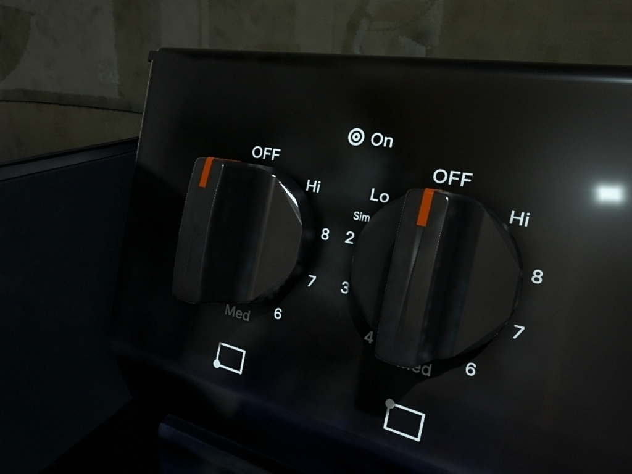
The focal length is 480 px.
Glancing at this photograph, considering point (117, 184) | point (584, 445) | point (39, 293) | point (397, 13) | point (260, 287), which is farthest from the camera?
point (397, 13)

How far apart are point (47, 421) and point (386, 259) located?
0.557 feet

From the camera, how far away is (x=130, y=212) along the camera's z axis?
214 millimetres

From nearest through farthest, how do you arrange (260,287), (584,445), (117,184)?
(584,445) → (260,287) → (117,184)

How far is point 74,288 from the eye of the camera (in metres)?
0.21

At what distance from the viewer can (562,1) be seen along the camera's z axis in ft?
0.76

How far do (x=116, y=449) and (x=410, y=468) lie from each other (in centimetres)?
16.9

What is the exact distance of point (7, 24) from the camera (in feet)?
1.35

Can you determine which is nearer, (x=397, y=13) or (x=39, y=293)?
(x=39, y=293)

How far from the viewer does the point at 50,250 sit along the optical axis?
0.653 ft

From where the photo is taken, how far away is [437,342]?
0.465ft

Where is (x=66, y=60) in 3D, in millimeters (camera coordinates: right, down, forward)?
(-203, -144, 389)

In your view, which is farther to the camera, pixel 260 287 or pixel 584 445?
pixel 260 287

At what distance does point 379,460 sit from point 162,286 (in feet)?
0.37

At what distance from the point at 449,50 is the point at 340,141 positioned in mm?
125

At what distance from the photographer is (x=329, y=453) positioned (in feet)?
0.60

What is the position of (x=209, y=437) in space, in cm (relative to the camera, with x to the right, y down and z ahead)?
(-5.6, 10.6, 25.2)

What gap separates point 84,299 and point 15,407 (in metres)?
0.05

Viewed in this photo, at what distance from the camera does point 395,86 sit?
166mm

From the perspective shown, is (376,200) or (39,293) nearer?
(376,200)

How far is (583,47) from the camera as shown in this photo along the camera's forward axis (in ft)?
0.76

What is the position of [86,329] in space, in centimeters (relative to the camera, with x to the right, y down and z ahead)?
(-10.7, 4.3, 22.3)

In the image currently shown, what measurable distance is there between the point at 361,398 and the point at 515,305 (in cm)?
6.3
